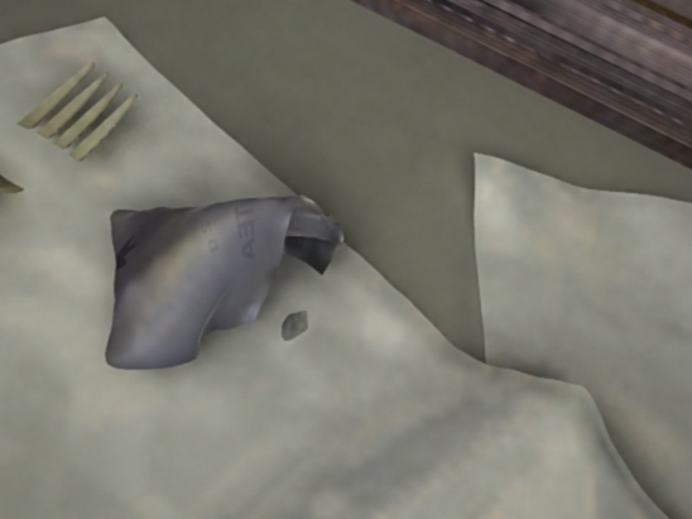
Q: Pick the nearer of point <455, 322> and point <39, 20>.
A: point <455, 322>
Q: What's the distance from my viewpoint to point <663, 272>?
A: about 28.7cm
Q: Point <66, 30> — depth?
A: about 30.5cm
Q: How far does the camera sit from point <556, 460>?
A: about 20.6cm
